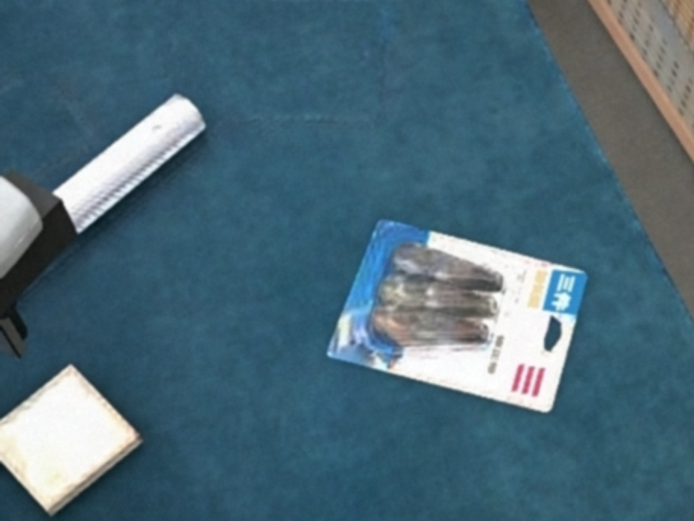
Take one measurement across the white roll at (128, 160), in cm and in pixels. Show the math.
Real span ≈ 3.4 cm
Opposite edges: (115, 143), (143, 179)
Apparent span = √((143 - 115)² + (179 - 143)²) = 46 px
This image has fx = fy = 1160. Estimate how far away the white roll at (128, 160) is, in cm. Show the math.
Distance from the camera = focal length · real span / apparent span = 1160 · 3.4 / 46 = 85.7 cm
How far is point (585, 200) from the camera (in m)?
0.94
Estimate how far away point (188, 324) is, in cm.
86.4
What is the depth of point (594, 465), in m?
0.82
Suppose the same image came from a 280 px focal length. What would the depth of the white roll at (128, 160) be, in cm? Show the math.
Distance from the camera = focal length · real span / apparent span = 280 · 3.4 / 46 = 20.7 cm
